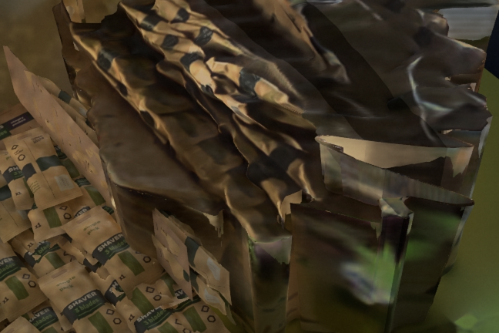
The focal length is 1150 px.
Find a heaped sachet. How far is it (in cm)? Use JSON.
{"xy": [49, 175], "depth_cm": 162.7}
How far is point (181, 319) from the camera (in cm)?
148.6
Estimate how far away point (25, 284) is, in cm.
154.9
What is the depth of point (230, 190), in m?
1.45
